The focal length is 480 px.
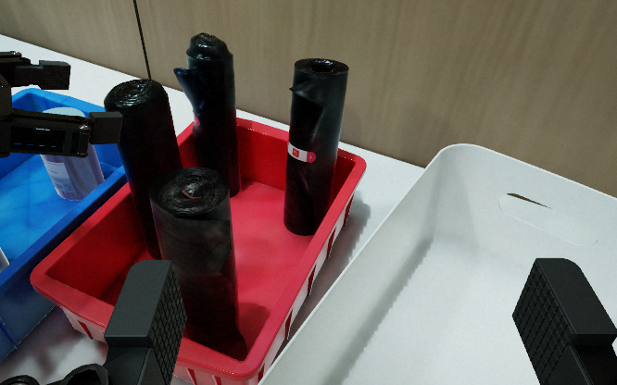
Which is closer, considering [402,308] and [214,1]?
[402,308]

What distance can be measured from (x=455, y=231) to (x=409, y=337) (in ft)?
0.387

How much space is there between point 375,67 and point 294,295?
0.939 ft

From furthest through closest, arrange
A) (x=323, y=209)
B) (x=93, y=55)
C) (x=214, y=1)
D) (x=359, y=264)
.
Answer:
(x=93, y=55)
(x=214, y=1)
(x=323, y=209)
(x=359, y=264)

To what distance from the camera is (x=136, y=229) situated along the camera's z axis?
1.399 ft

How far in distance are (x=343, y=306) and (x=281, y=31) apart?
0.341 m

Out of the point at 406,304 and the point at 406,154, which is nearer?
the point at 406,304

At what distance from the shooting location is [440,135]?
531mm

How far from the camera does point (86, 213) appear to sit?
38.8cm

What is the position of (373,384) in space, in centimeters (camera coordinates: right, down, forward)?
(5.0, 14.8, 36.2)

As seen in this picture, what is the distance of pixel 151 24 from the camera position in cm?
60.8

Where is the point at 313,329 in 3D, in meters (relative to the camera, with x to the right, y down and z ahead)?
(0.003, 0.082, 0.281)

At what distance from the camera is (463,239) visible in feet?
1.493

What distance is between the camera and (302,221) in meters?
0.456

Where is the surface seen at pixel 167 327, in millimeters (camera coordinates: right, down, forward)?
(-27, 25, 89)

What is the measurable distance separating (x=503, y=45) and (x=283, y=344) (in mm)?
335

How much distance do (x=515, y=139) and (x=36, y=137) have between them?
435mm

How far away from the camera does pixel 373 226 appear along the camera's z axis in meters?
0.489

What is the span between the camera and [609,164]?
471 mm

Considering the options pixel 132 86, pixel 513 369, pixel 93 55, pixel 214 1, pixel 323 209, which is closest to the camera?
pixel 132 86

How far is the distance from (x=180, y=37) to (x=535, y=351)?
593mm

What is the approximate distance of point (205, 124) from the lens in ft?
1.441

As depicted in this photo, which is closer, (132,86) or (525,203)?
(132,86)
